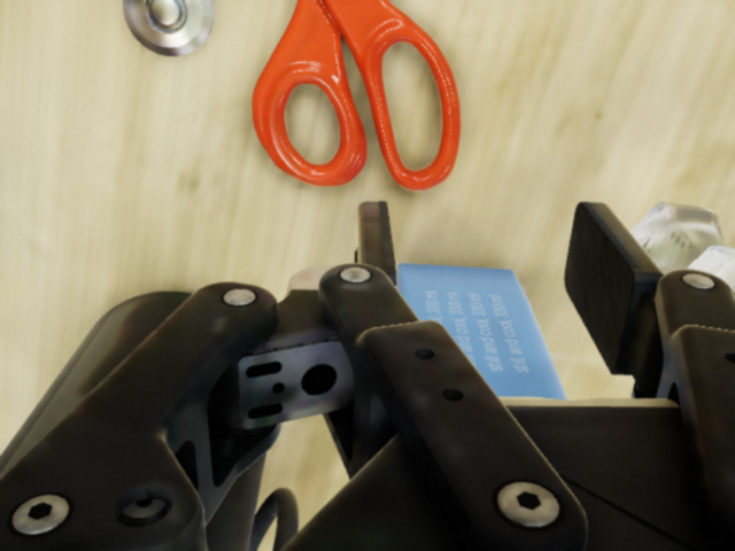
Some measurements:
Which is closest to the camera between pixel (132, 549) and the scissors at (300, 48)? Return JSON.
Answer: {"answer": "pixel (132, 549)"}
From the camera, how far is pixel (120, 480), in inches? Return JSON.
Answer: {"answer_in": 3.2}
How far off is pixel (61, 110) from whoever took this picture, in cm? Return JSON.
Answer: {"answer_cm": 28.9}
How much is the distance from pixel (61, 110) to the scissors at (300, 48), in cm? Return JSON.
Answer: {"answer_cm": 9.8}
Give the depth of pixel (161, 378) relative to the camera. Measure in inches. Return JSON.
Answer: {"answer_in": 3.8}
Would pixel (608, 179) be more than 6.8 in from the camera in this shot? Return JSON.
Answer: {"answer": true}
